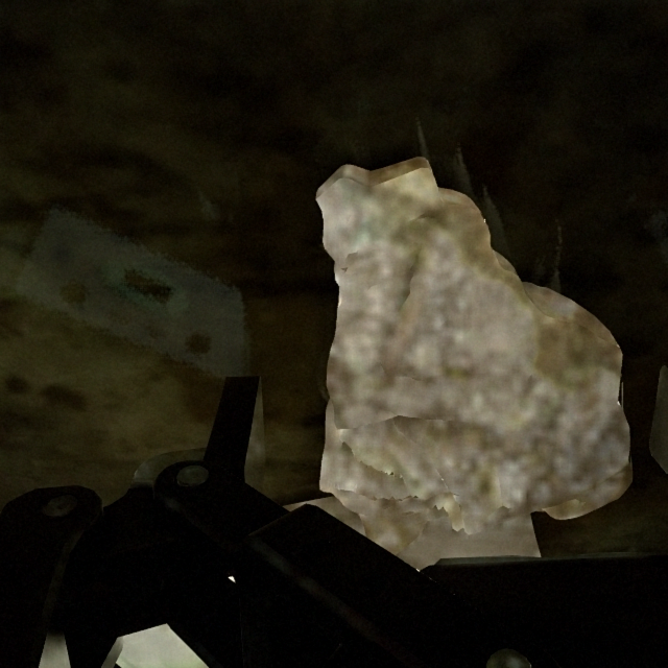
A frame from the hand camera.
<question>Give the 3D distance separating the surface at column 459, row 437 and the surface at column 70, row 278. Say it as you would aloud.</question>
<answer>Three inches</answer>
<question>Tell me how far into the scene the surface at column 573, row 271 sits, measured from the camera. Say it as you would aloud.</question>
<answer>Six inches</answer>
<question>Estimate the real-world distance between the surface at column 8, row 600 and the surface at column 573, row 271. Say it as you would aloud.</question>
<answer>Five inches</answer>
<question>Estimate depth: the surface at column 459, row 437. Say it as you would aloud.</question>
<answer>Six inches</answer>
